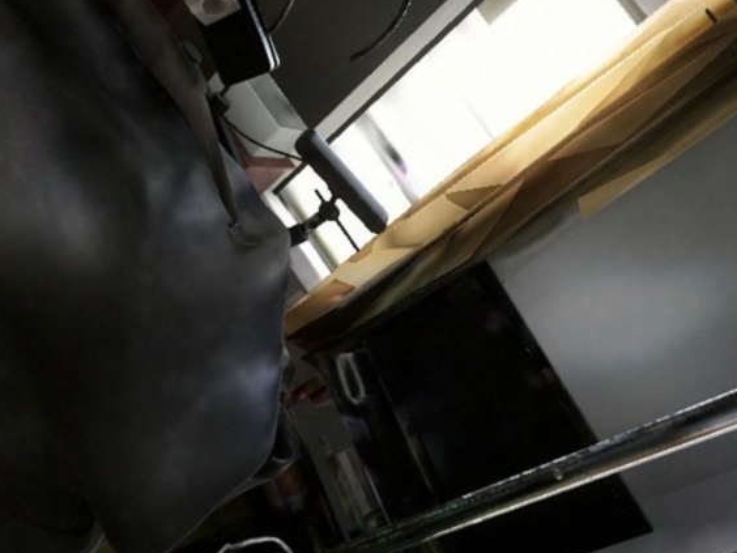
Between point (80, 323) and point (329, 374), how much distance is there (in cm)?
171.7

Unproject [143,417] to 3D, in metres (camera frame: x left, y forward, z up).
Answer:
(0.108, 0.229, -0.068)

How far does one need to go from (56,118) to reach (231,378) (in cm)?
14.2

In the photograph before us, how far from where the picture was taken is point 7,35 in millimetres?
169

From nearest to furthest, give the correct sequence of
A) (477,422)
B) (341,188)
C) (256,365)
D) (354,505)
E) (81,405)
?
(81,405)
(256,365)
(341,188)
(477,422)
(354,505)

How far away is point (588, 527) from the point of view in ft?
4.91

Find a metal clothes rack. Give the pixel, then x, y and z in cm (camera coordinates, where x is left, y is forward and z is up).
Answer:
[648,445], at (-25.9, 46.1, -15.6)

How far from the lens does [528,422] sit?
1642mm

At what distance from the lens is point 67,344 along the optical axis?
0.20 m

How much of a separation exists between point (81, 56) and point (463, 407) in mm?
1739

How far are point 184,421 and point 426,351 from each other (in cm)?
168.7

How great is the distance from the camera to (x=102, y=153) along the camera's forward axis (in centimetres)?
18.4

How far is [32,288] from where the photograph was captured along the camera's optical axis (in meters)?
0.19

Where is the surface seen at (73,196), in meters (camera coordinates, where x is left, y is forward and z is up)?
(0.113, 0.184, 0.030)

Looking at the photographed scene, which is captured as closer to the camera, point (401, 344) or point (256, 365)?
point (256, 365)

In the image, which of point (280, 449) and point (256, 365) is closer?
point (256, 365)

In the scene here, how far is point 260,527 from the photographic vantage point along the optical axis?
4.399 feet

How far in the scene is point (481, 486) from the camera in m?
1.69
